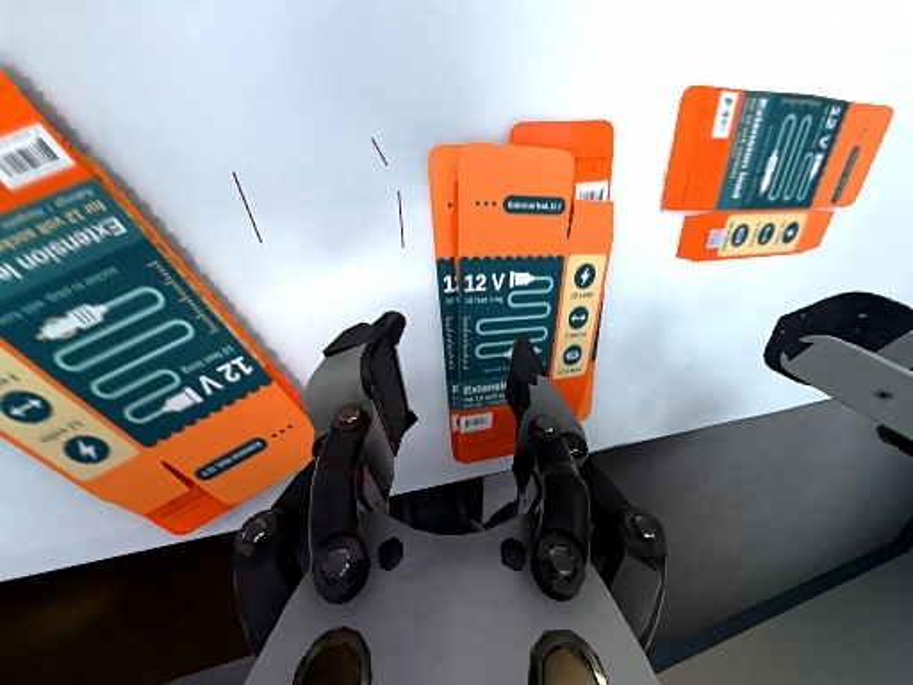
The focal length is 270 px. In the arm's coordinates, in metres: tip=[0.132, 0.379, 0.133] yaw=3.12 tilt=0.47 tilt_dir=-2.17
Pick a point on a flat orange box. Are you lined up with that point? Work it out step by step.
Flat orange box: pixel (755, 141)
Spot straight below the gripper: (423, 300)
Error right in the image ≈ 0.335 m
Error up in the image ≈ 0.134 m
Image right, in the arm's axes = (cos(yaw), sin(yaw)) = (cos(3.12), sin(3.12)) = (-1.000, 0.022)
Image up, in the arm's axes = (-sin(yaw), cos(yaw)) = (-0.022, -1.000)
Move = error right · image right + error up · image up = 0.335 · (-1.000, 0.022) + 0.134 · (-0.022, -1.000) = (-0.338, -0.127) m
Target = tip + move = (0.132, 0.379) + (-0.338, -0.127) = (-0.206, 0.252) m
Distance to move = √((-0.338)² + (-0.127)²) = 0.361 m
Lined up (within 0.02 m)? 0.361 ≥ 0.02, so no
